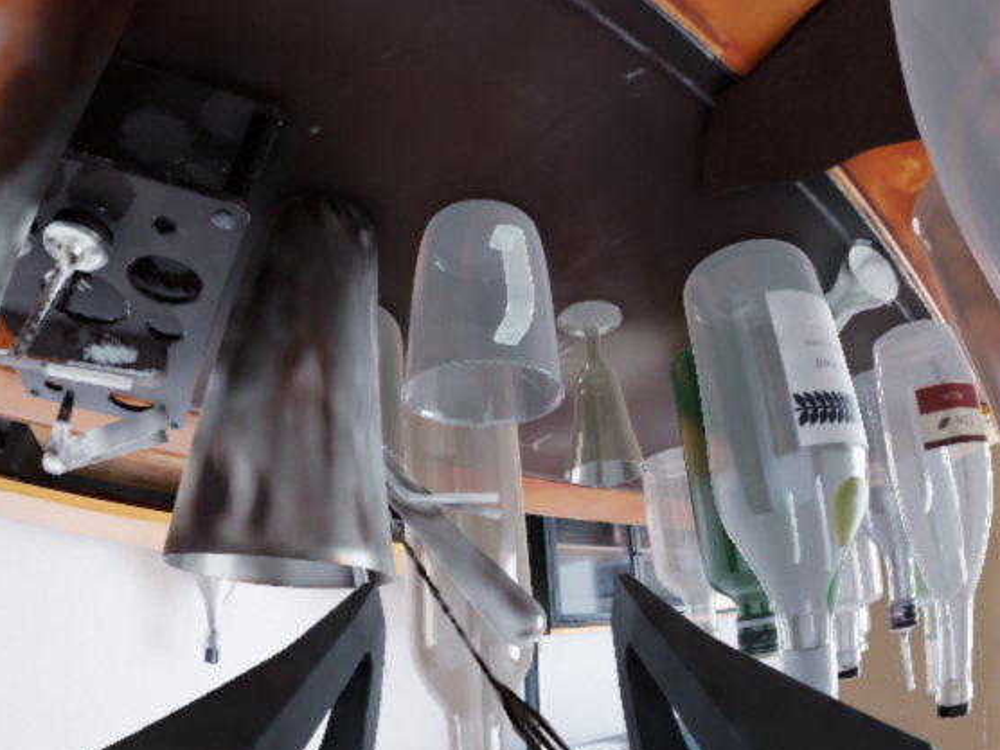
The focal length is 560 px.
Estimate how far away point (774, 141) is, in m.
0.20
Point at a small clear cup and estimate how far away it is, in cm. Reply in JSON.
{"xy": [481, 342], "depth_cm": 21.3}
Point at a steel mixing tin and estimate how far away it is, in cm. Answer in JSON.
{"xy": [267, 418], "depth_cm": 18.2}
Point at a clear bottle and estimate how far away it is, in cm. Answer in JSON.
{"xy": [930, 437], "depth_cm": 30.1}
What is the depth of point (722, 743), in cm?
5.3
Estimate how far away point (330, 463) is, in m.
0.18
